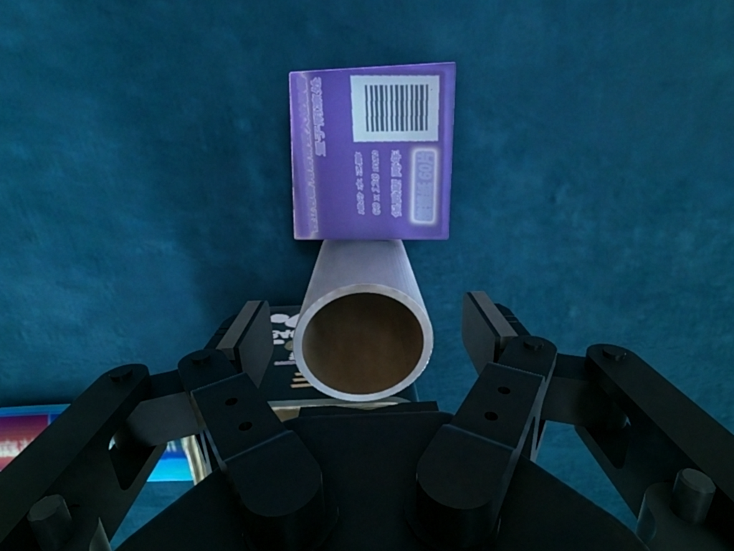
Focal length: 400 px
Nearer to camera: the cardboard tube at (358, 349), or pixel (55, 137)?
cardboard tube at (358, 349)
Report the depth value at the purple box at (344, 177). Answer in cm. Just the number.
16.2
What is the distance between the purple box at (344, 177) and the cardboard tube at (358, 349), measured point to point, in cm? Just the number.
7.2
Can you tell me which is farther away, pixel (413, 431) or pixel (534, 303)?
pixel (534, 303)
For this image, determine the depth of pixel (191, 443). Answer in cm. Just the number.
15.4
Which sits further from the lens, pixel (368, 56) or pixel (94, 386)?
pixel (368, 56)
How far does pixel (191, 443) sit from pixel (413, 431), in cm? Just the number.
11.2
